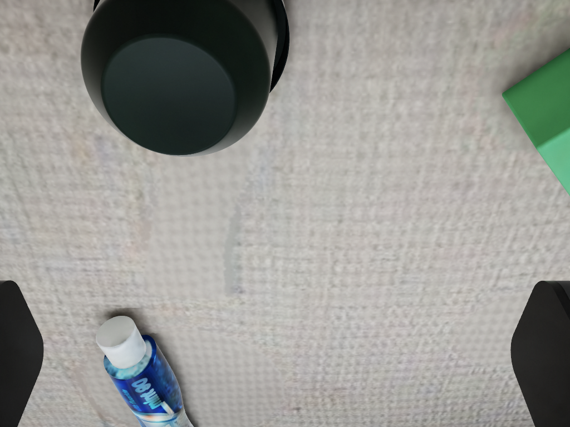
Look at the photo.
**Tell me the distance between point (x=378, y=31) and point (x=462, y=210). Answer in centimetres. No need to be exact. Answer in a sentence.**
The 3D distance between point (x=378, y=31) and point (x=462, y=210) comes to 12 cm.

**Based on this photo, what's the distance between point (x=380, y=226) and point (x=160, y=30), in centimetres? No need to be exact. Answer in a sentence.**
The straight-line distance between point (x=380, y=226) and point (x=160, y=30) is 19 cm.

**how far away is point (x=74, y=28) from the camera in this shot
Answer in centimetres. No need to be exact. Answer in a sentence.**
Seen from the camera, point (x=74, y=28) lies at a depth of 24 cm.

**If I'm looking through this camera, how far away is point (x=380, y=226), in centimetres? No need to be exact. Answer in a sentence.**
The range from the camera to point (x=380, y=226) is 32 cm.

